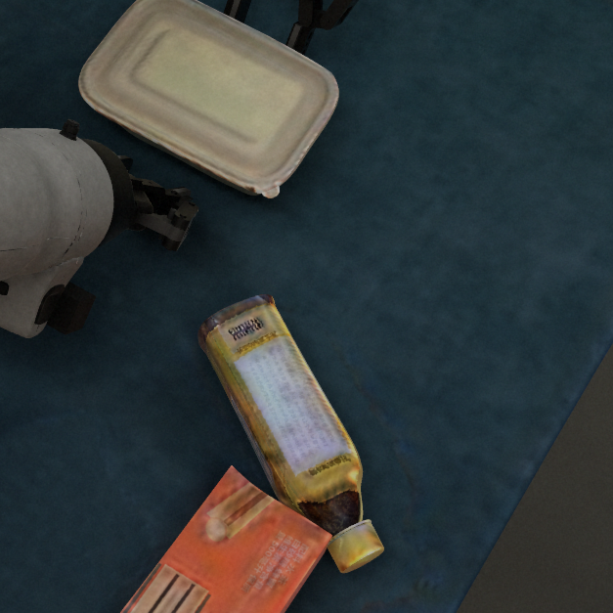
- camera-to-yellow bottle at pixel (242,337) distance: 32.2 in
- depth to the point at (134,262): 35.6 in
- the point at (198,81)–the yellow bottle at pixel (242,337) distance: 8.8 in
- est. distance the point at (528,459) to the point at (529,429): 0.9 in
- the point at (529,429) observed depth: 34.0 in
- camera-to-point at (198,81) distance: 35.9 in
